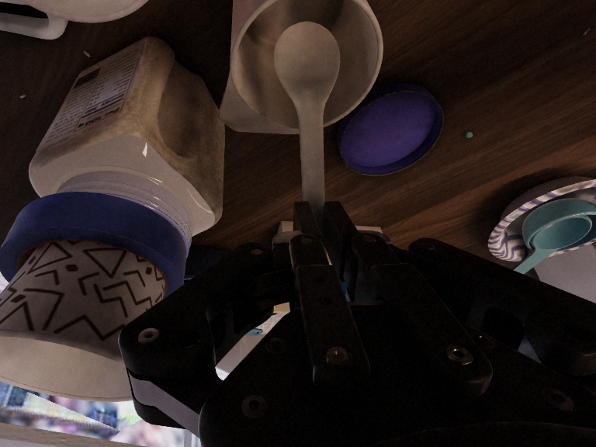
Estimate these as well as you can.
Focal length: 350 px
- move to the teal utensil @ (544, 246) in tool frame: 0.33 meters right, 0.15 meters down and 0.23 meters forward
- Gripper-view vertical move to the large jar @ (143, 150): up
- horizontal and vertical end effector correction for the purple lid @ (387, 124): 0.10 meters right and 0.01 meters up
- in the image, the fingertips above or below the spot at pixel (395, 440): above
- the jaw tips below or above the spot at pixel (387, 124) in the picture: below
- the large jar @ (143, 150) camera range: 0.20 meters
